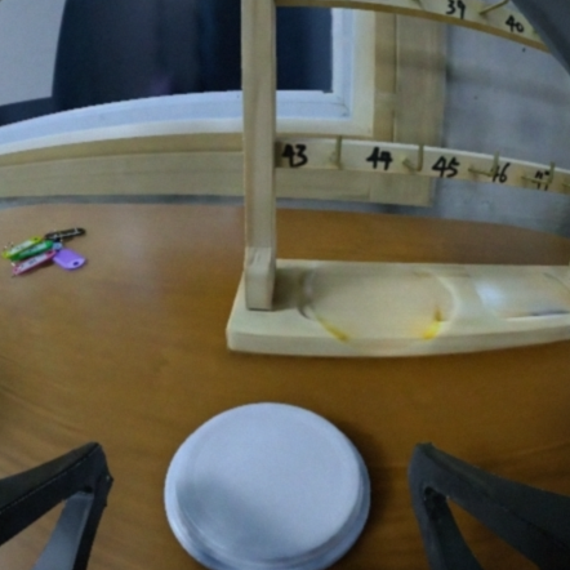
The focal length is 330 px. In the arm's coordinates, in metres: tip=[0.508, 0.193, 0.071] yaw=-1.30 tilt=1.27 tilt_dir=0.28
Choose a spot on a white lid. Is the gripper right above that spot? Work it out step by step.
White lid: pixel (292, 480)
Going straight down, the gripper lands at: (259, 499)
Gap right in the image ≈ 0.011 m
Gap up in the image ≈ 0.007 m
Image right, in the arm's axes = (cos(yaw), sin(yaw)) = (cos(-1.30), sin(-1.30)) = (0.267, -0.964)
Image up, in the arm's axes = (-sin(yaw), cos(yaw)) = (0.964, 0.267)
Move = gap right × image right + gap up × image up = 0.011 × (0.267, -0.964) + 0.007 × (0.964, 0.267) = (0.010, -0.009) m
Goal = tip + move = (0.508, 0.193) + (0.010, -0.009) = (0.518, 0.184) m
Length of the move = √(0.010² + (-0.009)²) = 0.013 m
Lined up (within 0.02 m)? 0.013 < 0.02, so yes
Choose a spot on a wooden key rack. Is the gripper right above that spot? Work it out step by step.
Wooden key rack: pixel (317, 326)
Going straight down, the gripper lands at: (259, 499)
Gap right in the image ≈ 0.031 m
Gap up in the image ≈ 0.095 m
Image right, in the arm's axes = (cos(yaw), sin(yaw)) = (cos(-1.30), sin(-1.30)) = (0.267, -0.964)
Image up, in the arm's axes = (-sin(yaw), cos(yaw)) = (0.964, 0.267)
Move = gap right × image right + gap up × image up = 0.031 × (0.267, -0.964) + 0.095 × (0.964, 0.267) = (0.100, -0.005) m
Goal = tip + move = (0.508, 0.193) + (0.100, -0.005) = (0.608, 0.188) m
Length of the move = √(0.100² + (-0.005)²) = 0.100 m
Lined up (within 0.02 m)? 0.100 ≥ 0.02, so no
